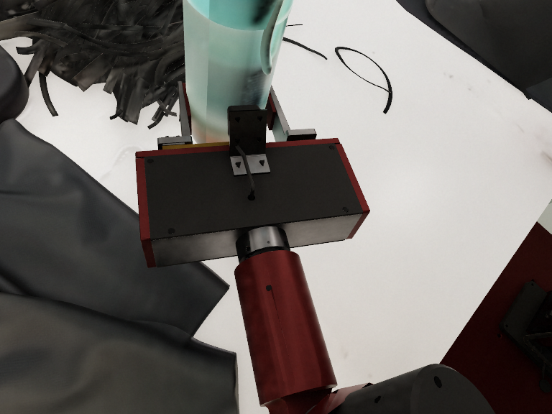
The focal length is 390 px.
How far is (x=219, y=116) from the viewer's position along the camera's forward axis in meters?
0.316

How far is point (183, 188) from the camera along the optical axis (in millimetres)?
265

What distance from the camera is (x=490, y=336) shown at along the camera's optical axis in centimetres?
91.7

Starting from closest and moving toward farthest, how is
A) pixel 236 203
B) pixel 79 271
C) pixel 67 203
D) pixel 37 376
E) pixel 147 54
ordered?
pixel 236 203, pixel 37 376, pixel 79 271, pixel 67 203, pixel 147 54

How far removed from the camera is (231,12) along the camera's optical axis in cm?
22.5

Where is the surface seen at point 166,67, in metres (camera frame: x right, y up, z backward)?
(-0.141, 0.179, -0.496)

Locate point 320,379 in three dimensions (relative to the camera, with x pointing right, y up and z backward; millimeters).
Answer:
(25, -94, -211)

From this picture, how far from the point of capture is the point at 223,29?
0.782 ft

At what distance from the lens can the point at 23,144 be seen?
1.475 feet

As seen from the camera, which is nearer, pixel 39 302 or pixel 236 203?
pixel 236 203

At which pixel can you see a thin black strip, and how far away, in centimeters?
[389, 102], 59.9 centimeters

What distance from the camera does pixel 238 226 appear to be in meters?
0.256

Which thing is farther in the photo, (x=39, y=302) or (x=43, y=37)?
(x=43, y=37)

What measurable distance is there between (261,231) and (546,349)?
3.222 ft

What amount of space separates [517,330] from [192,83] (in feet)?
3.200

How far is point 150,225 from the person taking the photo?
24.5cm

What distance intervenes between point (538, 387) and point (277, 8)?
104.4cm

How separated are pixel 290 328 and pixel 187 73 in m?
0.207
